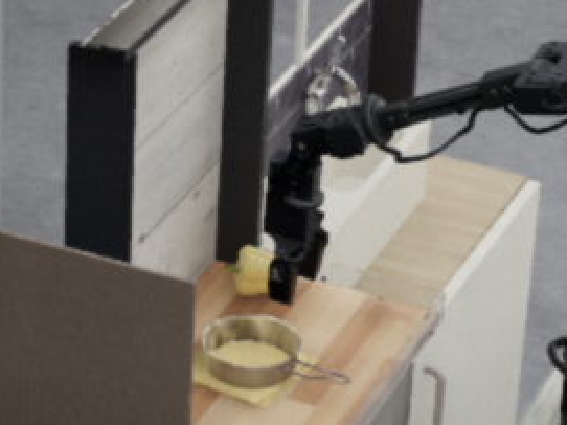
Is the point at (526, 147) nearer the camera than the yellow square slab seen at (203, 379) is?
No.
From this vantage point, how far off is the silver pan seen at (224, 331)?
329 centimeters.
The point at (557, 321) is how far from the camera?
440 centimeters.
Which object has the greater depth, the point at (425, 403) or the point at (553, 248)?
The point at (553, 248).
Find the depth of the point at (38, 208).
460 centimeters.
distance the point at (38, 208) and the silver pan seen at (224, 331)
134 centimeters.
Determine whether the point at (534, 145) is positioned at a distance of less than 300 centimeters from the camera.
No.
